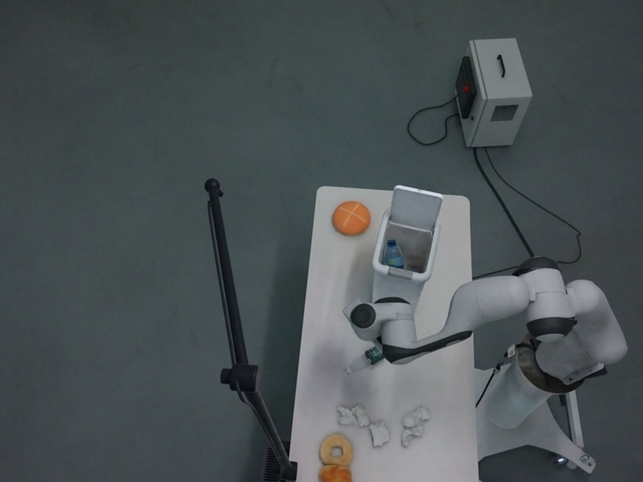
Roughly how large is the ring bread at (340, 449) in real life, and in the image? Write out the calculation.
Real size ≈ 10.5 cm
Opposite edges: (319, 448), (352, 451)
Apparent size = sqrt((352 - 319)^2 + (451 - 448)^2) = 33 px
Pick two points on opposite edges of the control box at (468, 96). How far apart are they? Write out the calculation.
Real size ≈ 55.4 cm
Opposite edges: (467, 47), (471, 147)
Apparent size = sqrt((471 - 467)^2 + (147 - 47)^2) = 100 px
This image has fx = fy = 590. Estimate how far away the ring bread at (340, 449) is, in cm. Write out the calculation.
Distance = focal length * real size / apparent size = 590 * 10.5 / 33 = 187.7 cm
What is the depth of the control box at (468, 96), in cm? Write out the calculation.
Distance = focal length * real size / apparent size = 590 * 55.4 / 100 = 326.9 cm
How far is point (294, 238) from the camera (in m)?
3.16
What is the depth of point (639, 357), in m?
2.80
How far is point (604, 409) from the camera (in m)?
2.68
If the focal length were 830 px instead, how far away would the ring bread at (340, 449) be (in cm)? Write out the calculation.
Distance = focal length * real size / apparent size = 830 * 10.5 / 33 = 264.1 cm
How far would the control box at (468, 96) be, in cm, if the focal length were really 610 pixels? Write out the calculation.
Distance = focal length * real size / apparent size = 610 * 55.4 / 100 = 337.9 cm
